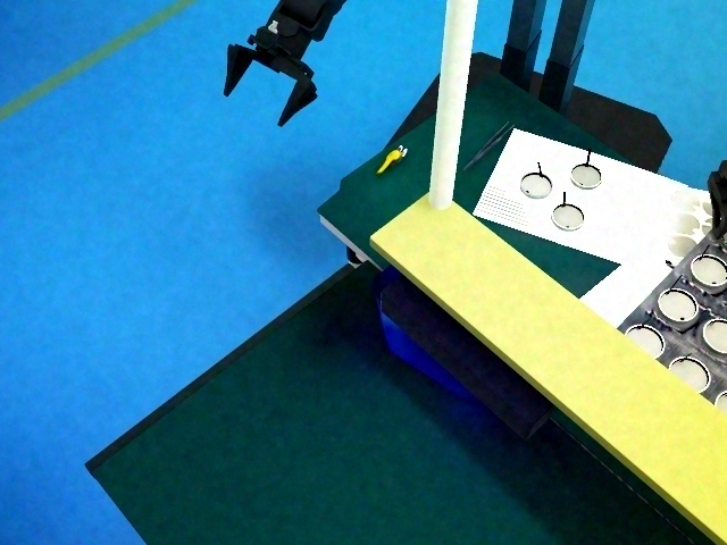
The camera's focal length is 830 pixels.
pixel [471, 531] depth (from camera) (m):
0.94
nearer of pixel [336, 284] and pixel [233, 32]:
pixel [336, 284]
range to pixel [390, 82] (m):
2.49
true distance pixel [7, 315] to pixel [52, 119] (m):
0.66
